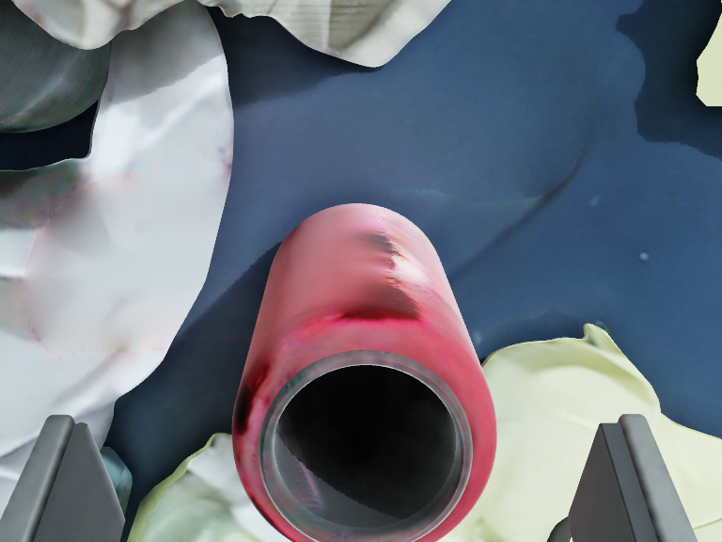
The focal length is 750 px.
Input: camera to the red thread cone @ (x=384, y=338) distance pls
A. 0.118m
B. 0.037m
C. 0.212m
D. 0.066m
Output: A. 0.118m
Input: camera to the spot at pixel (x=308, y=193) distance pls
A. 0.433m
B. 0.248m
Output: B. 0.248m
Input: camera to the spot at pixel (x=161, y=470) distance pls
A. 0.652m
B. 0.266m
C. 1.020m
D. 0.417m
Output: B. 0.266m
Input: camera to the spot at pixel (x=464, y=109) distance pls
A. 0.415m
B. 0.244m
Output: B. 0.244m
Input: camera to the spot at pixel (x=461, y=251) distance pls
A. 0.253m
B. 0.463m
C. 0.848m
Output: A. 0.253m
